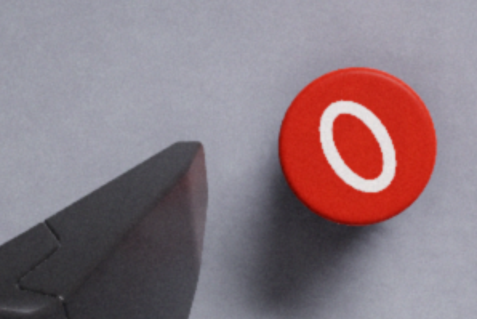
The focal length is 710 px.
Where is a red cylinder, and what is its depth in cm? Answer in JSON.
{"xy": [375, 169], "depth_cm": 12.6}
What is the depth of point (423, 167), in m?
0.126
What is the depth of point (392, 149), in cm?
12.6
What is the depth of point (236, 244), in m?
0.155
